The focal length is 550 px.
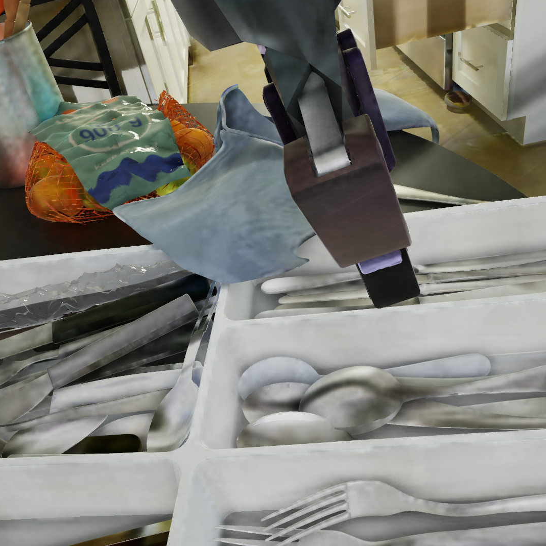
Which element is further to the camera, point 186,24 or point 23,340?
point 23,340

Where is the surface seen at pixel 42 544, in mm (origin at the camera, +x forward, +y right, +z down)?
(293, -123, 145)

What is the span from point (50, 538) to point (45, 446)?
51mm

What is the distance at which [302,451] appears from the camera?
10.28 inches

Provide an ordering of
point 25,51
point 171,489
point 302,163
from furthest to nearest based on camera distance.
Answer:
point 25,51 > point 171,489 > point 302,163

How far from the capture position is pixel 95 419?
0.335 meters

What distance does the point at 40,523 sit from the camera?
0.303m

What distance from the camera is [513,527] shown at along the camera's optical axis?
0.819 ft

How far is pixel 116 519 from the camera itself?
0.296m

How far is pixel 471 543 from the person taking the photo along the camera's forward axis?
0.246m

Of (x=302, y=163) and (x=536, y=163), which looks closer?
(x=302, y=163)

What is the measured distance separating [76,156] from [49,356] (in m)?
0.252

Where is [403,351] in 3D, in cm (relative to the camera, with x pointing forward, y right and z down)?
(33.8, 8.1, 4.8)

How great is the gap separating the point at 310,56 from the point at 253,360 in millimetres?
231

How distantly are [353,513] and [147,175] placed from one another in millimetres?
375

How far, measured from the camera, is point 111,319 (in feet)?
1.258

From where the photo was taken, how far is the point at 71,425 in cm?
33.2
